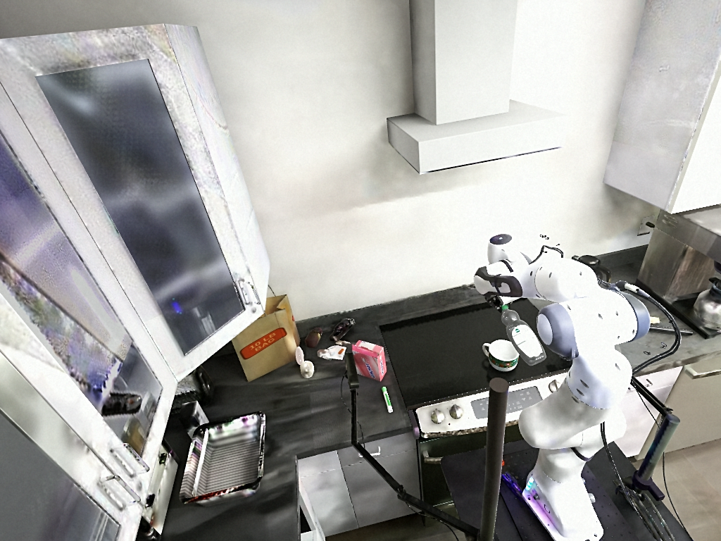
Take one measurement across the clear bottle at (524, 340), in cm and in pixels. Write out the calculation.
True size ≈ 21.9 cm
Endpoints: (504, 310), (539, 362)
Size in the image = √((539 - 504)² + (362 - 310)²) = 63 px
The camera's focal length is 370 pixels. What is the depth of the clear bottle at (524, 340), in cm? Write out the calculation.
Depth = focal length · true size / size in the image = 370 · 21.9 / 63 = 128.6 cm
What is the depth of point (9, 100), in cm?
71.7
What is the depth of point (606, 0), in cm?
138.5
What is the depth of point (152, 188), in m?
0.98
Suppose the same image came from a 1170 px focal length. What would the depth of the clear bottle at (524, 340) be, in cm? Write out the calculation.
Depth = focal length · true size / size in the image = 1170 · 21.9 / 63 = 406.7 cm
